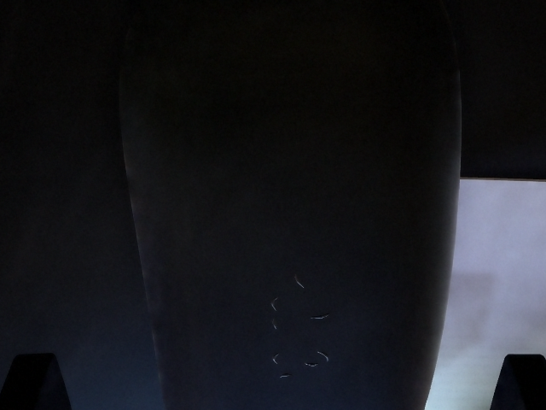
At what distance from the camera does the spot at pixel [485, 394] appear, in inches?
8.8 in
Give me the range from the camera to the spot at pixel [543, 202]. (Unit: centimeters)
17.5 cm
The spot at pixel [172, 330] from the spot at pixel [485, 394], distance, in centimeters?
12.3 cm
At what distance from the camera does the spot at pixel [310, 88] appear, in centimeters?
11.9 cm
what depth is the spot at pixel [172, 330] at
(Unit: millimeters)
156 mm
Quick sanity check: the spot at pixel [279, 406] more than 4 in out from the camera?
Yes
